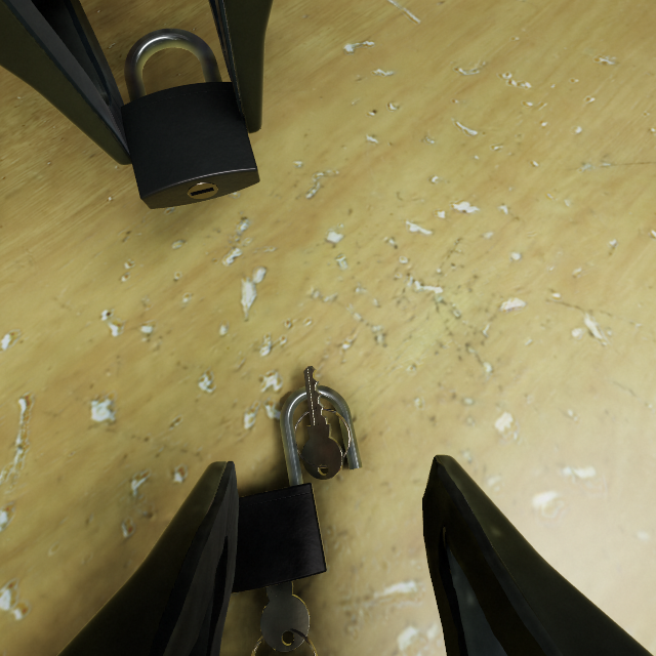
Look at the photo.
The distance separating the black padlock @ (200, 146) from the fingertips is 9.3 centimetres.
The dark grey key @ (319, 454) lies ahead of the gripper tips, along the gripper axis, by 4.3 centimetres.
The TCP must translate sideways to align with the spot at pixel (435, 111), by 6.1 centimetres to the right.
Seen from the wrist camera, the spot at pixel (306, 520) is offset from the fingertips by 0.6 centimetres to the left.
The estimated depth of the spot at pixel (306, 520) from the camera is 14.9 centimetres.
